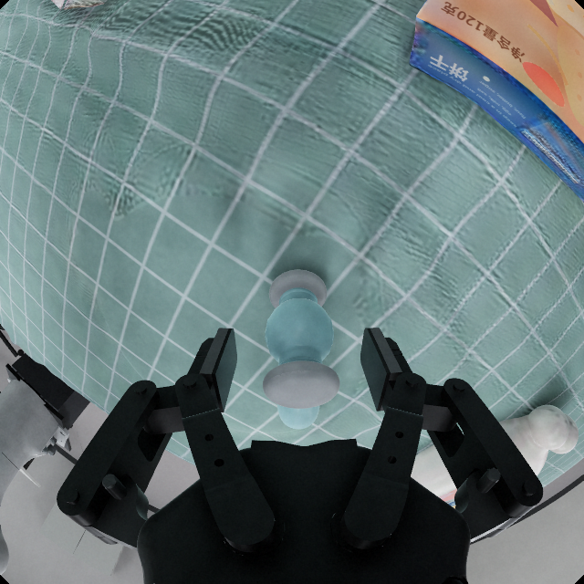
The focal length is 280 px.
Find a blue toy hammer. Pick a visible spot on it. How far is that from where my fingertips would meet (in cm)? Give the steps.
Where the fingertips would meet: pixel (299, 344), depth: about 13.8 cm
Blue toy hammer: pixel (290, 333), depth: about 12.6 cm
Ahead = object depth - fingertip depth = 12.6 - 13.8 = -1.2 cm
Right of the fingertips: about -0.4 cm
Down from the fingertips: about -0.8 cm
Straight-line distance = sqrt(ahead^2 + right^2 + down^2) = sqrt((-1.2)^2 + (-0.4)^2 + (-0.8)^2) = 1.5 cm
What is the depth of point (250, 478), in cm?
5.4
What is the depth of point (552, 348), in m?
0.164
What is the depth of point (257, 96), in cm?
11.3
